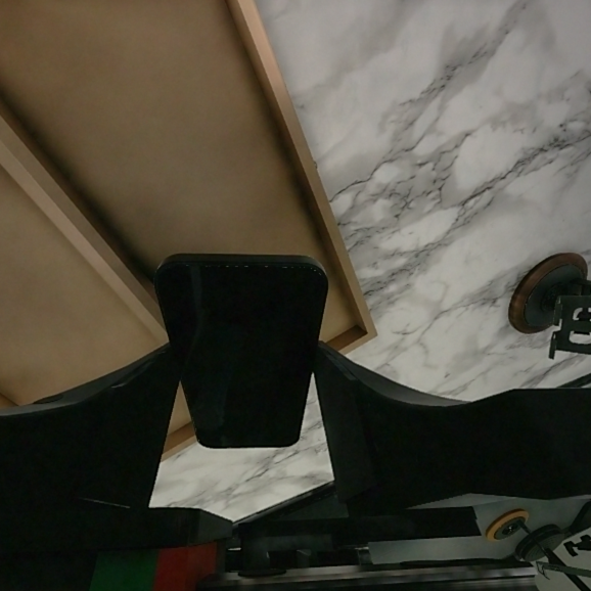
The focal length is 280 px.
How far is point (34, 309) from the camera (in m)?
0.195
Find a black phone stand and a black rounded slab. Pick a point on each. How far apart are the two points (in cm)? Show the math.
Black phone stand: pixel (527, 313), depth ≈ 30.7 cm
Black rounded slab: pixel (252, 391), depth ≈ 15.7 cm
Gap across the image ≈ 29.7 cm
Depth gap = 30.7 - 15.7 = 15.0 cm
Distance = √(gap across the image² + depth gap²) = √(29.7² + 15.0²) = 33.3 cm
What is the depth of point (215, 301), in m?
0.116
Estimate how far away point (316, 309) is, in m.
0.121
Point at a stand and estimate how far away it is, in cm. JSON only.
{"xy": [504, 529], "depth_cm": 55.3}
